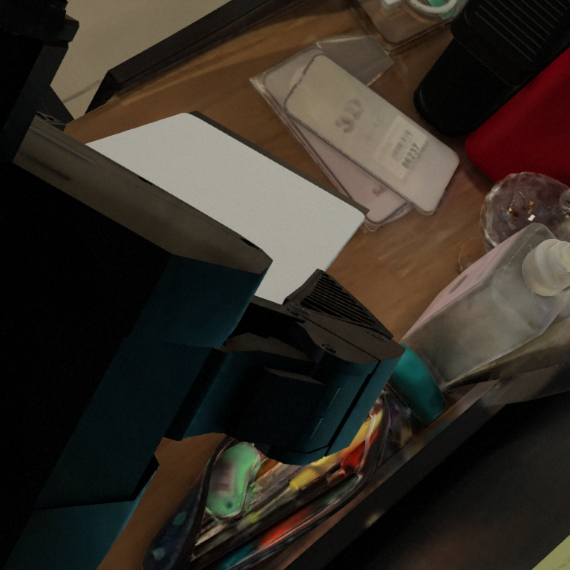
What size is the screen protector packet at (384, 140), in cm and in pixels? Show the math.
True size: about 13.6 cm
Opposite edges: (301, 80), (446, 185)
Size in pixels = sqrt((446 - 301)^2 + (185 - 80)^2) = 179 px
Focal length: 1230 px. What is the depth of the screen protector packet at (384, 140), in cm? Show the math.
Depth = focal length * true size / size in pixels = 1230 * 13.6 / 179 = 93.5 cm
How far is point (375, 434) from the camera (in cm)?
80.7
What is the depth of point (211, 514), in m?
0.762
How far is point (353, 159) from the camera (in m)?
0.915
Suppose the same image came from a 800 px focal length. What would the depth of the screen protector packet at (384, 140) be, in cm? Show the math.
Depth = focal length * true size / size in pixels = 800 * 13.6 / 179 = 60.8 cm
